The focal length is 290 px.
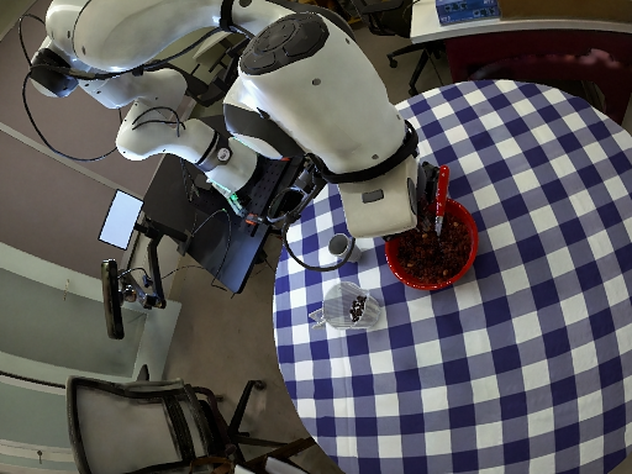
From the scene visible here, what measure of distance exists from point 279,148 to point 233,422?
1.541 meters

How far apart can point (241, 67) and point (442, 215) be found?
0.399 m

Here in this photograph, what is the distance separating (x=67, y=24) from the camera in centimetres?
18.2

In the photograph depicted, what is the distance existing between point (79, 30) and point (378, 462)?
0.769 meters

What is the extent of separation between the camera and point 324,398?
0.516 meters

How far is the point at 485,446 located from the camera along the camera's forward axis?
1.061ft

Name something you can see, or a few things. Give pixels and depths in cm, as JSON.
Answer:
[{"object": "red-handled utensil", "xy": [446, 173], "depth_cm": 44.5}, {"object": "red bowl", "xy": [461, 209], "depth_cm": 44.0}, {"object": "clear plastic measuring jug", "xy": [340, 299], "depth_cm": 52.9}]

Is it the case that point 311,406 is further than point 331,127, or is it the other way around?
point 311,406

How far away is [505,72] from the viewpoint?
0.712 meters

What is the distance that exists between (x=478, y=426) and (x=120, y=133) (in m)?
0.932

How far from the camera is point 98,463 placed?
21.91 inches

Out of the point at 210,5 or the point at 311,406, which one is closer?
the point at 210,5

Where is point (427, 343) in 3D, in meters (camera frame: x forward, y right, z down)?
(0.449, 0.190, 0.182)

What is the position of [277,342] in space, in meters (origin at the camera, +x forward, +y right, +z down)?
(0.625, -0.088, 0.238)

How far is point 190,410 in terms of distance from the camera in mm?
1039

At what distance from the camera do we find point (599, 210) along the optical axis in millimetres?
332

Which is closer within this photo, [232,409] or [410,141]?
[410,141]

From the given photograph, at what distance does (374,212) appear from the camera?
0.255m
